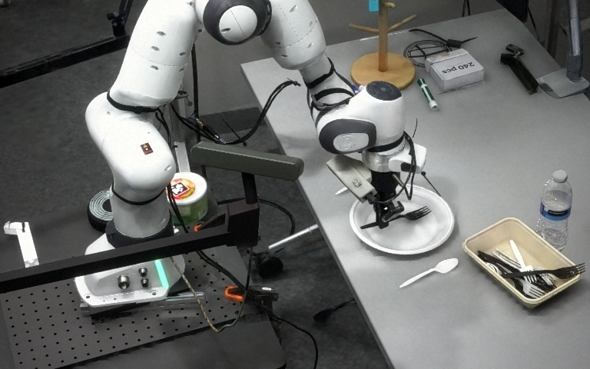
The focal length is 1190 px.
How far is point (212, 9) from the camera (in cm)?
203.4
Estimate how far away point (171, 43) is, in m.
2.083
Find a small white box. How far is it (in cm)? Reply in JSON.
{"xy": [459, 75], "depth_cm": 294.9}
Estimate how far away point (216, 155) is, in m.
1.846
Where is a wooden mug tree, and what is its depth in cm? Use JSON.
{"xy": [399, 72], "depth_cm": 299.9}
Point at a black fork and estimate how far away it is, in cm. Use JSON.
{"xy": [561, 273], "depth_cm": 241.1}
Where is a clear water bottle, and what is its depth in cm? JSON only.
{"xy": [561, 203], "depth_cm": 241.2}
